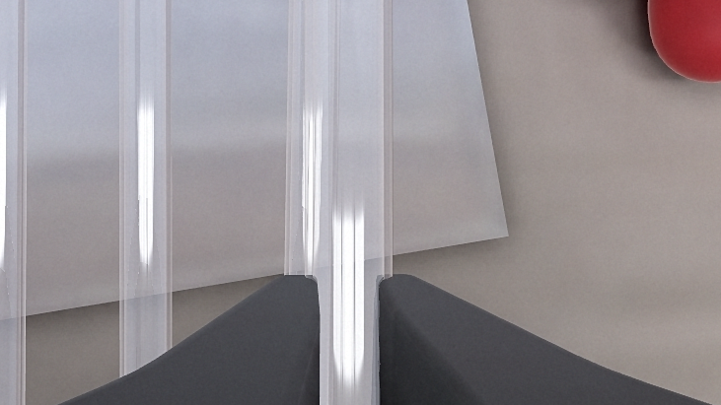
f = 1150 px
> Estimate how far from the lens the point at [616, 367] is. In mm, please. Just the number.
152
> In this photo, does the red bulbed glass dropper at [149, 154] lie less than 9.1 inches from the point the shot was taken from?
yes
